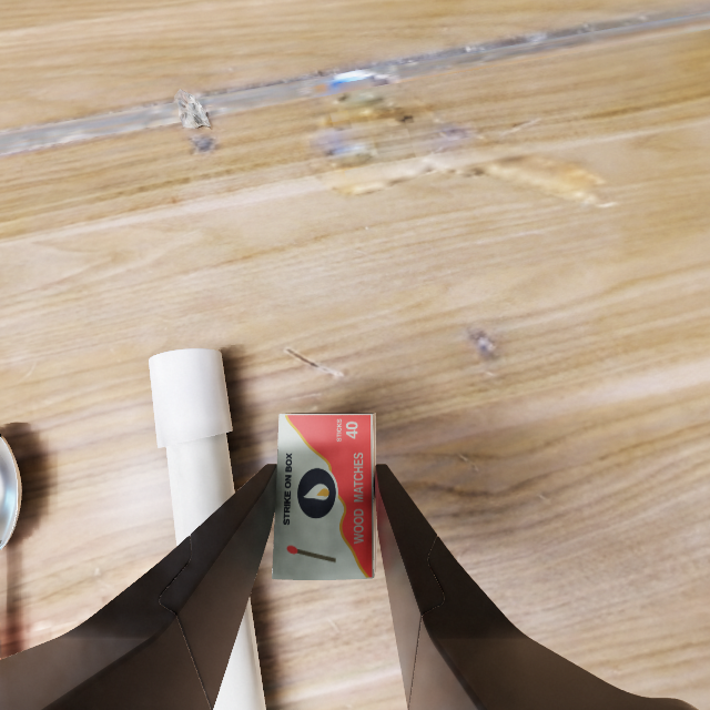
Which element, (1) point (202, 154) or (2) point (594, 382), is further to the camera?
(1) point (202, 154)

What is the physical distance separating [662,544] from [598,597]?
0.047 meters

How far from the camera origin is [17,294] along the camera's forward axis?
0.172 m

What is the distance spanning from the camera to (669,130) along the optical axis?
19.9cm

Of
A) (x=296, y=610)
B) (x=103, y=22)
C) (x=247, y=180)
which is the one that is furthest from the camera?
(x=103, y=22)

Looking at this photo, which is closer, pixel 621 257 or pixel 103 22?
pixel 621 257

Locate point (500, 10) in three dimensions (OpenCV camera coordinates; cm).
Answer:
(11.4, -26.9, 21.6)

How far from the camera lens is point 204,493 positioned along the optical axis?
0.419 feet

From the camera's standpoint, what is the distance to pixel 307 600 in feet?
0.478

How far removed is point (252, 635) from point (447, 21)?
1.360 ft

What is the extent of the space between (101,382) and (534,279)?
274 millimetres

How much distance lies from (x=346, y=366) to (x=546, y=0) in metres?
0.331

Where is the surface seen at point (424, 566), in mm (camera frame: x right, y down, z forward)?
(15, 46, 60)

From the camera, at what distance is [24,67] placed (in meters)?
0.201

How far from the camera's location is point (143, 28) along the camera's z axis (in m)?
0.208

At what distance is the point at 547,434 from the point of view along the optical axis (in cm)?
16.2

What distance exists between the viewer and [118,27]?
0.208 m

